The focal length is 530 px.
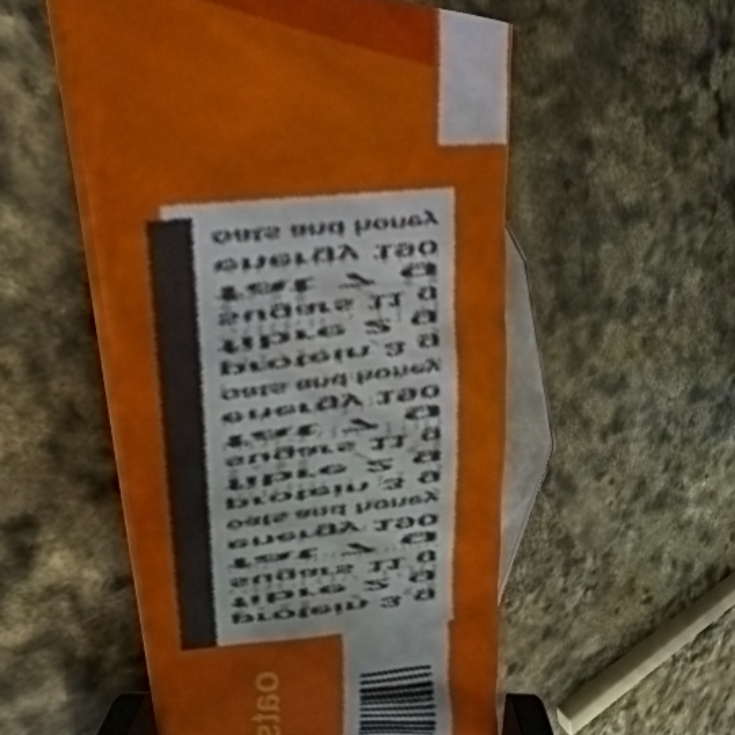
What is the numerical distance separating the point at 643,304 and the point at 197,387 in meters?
0.14

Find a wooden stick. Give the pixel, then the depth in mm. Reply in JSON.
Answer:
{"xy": [623, 673], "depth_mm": 196}

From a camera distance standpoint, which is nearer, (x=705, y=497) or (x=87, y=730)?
(x=87, y=730)

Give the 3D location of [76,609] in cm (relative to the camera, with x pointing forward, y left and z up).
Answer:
(10.7, 5.8, -4.8)

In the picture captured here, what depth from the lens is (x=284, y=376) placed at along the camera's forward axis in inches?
3.19

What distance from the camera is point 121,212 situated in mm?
68

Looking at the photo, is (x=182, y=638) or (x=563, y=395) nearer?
(x=182, y=638)

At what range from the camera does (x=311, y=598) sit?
9.5 cm

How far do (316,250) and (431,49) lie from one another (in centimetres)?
3.4

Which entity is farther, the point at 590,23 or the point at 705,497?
the point at 705,497

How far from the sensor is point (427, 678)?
0.10 meters

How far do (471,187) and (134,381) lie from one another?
5.9cm

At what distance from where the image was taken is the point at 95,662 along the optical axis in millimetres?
111

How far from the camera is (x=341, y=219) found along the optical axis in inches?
3.07

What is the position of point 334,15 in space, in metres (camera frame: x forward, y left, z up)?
(0.071, 0.005, 0.048)

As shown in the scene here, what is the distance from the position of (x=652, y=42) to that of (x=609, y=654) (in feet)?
0.66

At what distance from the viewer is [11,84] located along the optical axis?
3.20 inches

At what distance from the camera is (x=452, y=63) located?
0.256 ft

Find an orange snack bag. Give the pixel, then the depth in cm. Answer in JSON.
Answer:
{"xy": [299, 591], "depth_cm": 9.4}
